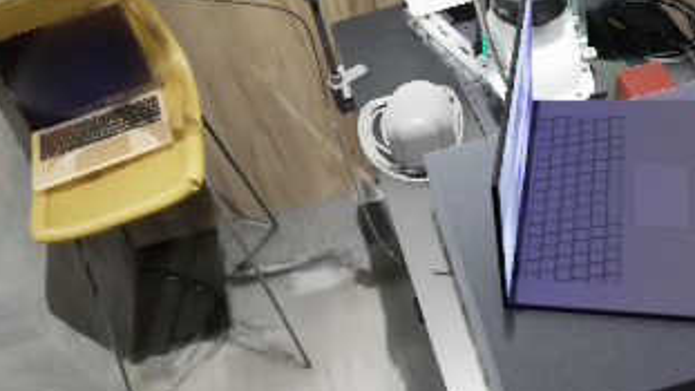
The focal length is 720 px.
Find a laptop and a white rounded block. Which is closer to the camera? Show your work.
Laptop: at (101, 65), depth ≈ 160.3 cm
White rounded block: at (421, 130), depth ≈ 107.9 cm
Compare the depths: 107.9 < 160.3
Closer: white rounded block
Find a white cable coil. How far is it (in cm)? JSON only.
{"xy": [365, 124], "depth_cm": 124.6}
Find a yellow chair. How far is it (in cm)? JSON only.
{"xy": [34, 3], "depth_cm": 155.1}
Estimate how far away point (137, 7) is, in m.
1.583
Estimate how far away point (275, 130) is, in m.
2.122
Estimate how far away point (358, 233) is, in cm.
229.0
